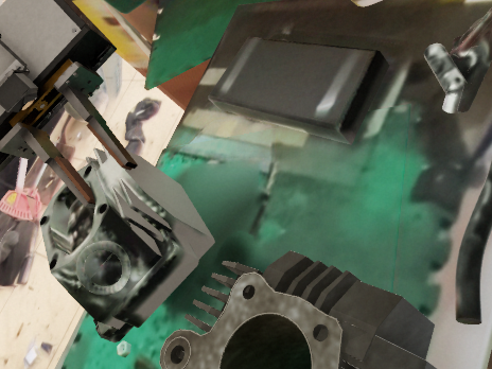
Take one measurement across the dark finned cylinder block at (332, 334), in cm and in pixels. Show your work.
Physical span ≈ 14.3 cm
Endpoints: (172, 334), (432, 334)
Span in pixels = 432 − 172 = 260 px
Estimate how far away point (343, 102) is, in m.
0.445
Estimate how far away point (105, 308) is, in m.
0.395
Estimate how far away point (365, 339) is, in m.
0.265
